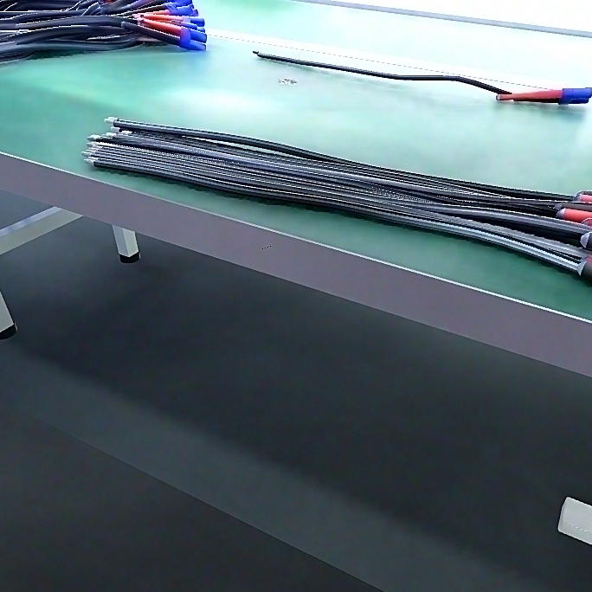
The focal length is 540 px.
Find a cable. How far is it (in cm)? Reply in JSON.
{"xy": [178, 176], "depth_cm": 29.1}
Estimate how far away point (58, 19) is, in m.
0.518
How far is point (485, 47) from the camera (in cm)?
71.6
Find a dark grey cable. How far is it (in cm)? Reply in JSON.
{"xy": [436, 200], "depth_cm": 28.4}
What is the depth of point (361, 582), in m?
0.892
